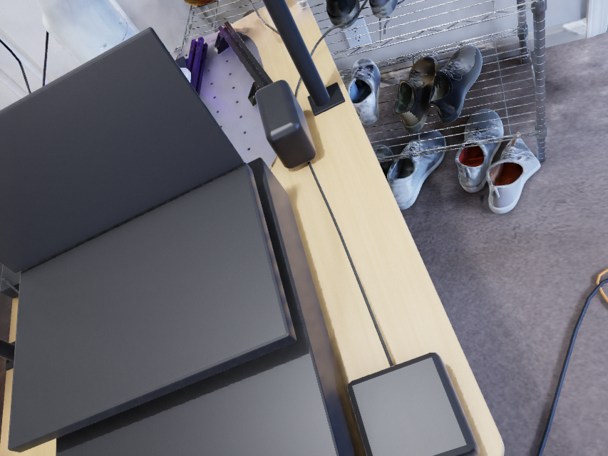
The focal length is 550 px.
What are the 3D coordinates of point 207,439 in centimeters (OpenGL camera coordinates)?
(-10.4, -22.8, -58.8)

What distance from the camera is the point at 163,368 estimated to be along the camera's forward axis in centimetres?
59.9

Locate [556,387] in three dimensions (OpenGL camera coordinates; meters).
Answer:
(0.591, -0.375, -1.315)

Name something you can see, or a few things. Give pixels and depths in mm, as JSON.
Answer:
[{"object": "metal wire shelf rack", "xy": [540, 127], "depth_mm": 1474}, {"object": "laptop computer", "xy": [112, 263], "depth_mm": 706}, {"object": "brown black shoe", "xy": [415, 83], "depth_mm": 1605}, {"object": "pale grey shoe", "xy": [368, 87], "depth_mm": 1744}, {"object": "charger", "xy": [286, 134], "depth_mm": 788}, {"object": "running shoe", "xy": [505, 190], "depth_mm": 1509}]

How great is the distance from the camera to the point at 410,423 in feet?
1.887

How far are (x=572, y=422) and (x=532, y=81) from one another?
3.370 feet

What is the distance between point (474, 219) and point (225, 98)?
2.927 feet

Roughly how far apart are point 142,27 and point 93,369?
1426 millimetres

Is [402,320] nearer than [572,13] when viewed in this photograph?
Yes

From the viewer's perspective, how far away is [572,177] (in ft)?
5.098

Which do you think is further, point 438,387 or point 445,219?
point 445,219

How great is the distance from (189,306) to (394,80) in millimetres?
1509

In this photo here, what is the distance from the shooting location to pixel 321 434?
547 mm

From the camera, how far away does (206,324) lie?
23.85 inches

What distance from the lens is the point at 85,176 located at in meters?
0.667

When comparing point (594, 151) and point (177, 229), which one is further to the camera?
point (594, 151)

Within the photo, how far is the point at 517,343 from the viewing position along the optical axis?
54.80 inches

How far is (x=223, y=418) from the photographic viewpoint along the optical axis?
1.946 feet
